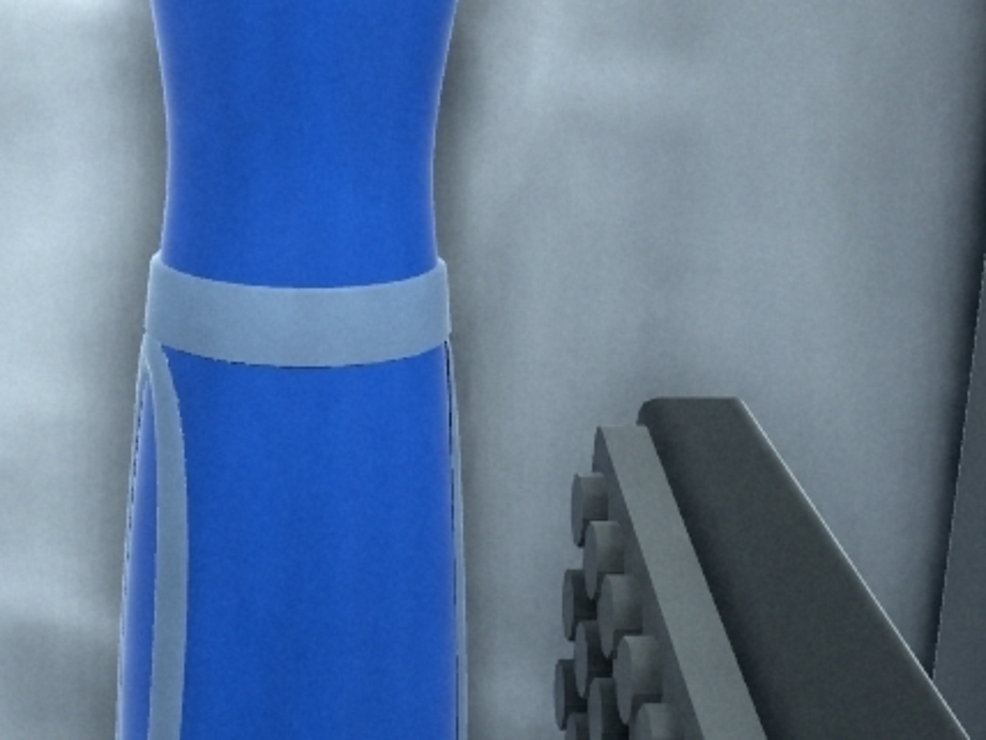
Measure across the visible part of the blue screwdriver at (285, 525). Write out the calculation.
Physical size ≈ 1.9 cm
Edge pixels: (126, 525), (462, 525)
Size in pixels = 462 − 126 = 336 px
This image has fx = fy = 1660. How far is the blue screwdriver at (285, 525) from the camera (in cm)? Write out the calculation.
Depth = focal length × physical size / size in pixels = 1660 × 1.9 / 336 = 9.4 cm
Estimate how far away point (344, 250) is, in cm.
8.5
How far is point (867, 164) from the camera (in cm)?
9.9
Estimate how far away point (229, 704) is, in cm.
9.2
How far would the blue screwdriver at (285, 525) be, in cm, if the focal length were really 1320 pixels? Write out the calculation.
Depth = focal length × physical size / size in pixels = 1320 × 1.9 / 336 = 7.5 cm
